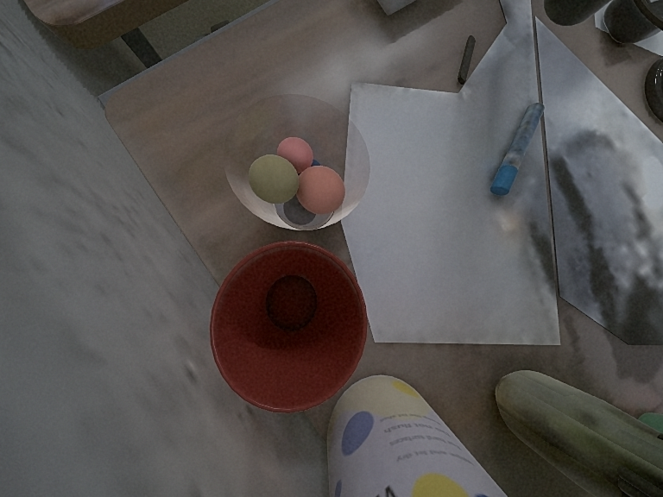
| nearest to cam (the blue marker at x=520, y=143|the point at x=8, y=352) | The point at x=8, y=352 |
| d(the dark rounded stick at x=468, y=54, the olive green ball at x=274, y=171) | 10.7 inches |
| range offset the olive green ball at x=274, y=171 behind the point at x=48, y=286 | 2.8 inches |
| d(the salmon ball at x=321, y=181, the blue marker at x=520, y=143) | 9.0 inches |
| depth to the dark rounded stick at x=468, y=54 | 10.9 inches |
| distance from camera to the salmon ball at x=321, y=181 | 7.2 inches |
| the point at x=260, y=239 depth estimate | 10.0 inches |
